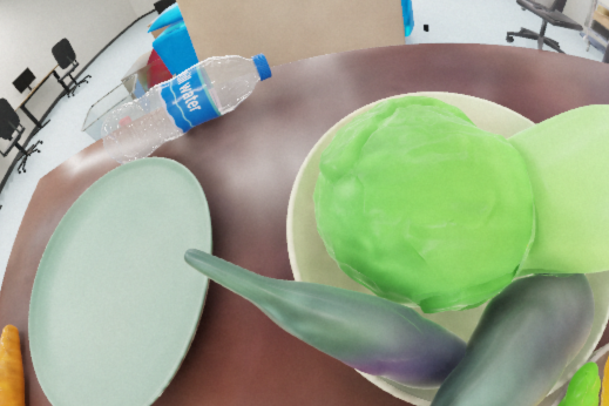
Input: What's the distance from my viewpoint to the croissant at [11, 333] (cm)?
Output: 19.7 centimetres.
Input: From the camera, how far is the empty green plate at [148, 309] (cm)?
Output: 18.8 centimetres.
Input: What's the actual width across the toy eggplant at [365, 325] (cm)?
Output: 1.7 centimetres.
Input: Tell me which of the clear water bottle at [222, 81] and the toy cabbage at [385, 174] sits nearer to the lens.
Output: The toy cabbage.
